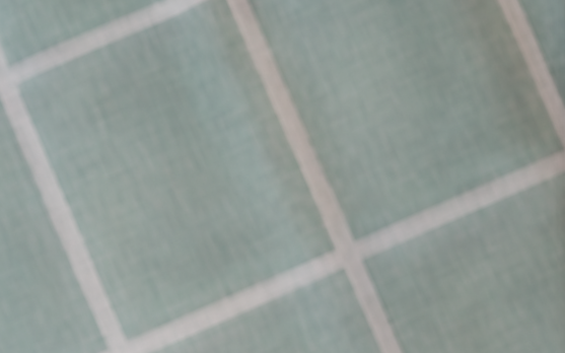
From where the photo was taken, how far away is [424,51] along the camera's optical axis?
0.711ft

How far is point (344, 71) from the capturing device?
0.217 metres

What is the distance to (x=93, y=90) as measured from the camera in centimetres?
21.8

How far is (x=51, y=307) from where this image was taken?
0.710 ft

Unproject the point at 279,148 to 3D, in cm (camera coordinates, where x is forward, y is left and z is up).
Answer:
(21.5, 0.0, 0.4)

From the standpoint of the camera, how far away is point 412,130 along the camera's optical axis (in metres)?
0.216

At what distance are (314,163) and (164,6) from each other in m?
0.034

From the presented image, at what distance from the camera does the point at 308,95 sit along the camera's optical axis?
0.218m

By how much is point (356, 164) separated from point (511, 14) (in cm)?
3.4

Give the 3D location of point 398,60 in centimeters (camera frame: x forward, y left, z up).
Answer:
(21.7, -1.8, 1.8)

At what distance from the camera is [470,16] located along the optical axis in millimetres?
217

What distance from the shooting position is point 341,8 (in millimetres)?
218

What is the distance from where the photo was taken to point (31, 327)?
0.216m

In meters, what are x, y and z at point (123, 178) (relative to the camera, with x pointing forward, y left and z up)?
(0.217, 0.025, 0.000)
